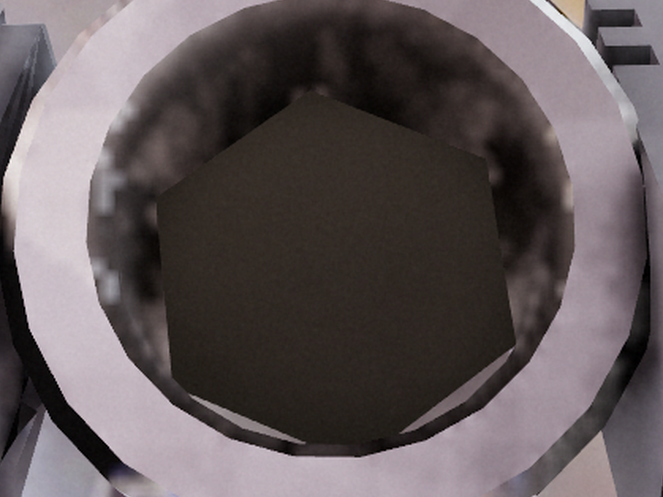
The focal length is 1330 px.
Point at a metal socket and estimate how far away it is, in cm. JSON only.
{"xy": [428, 325], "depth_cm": 5.7}
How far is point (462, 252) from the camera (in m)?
0.06
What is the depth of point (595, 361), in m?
0.05
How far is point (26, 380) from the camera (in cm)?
5.8
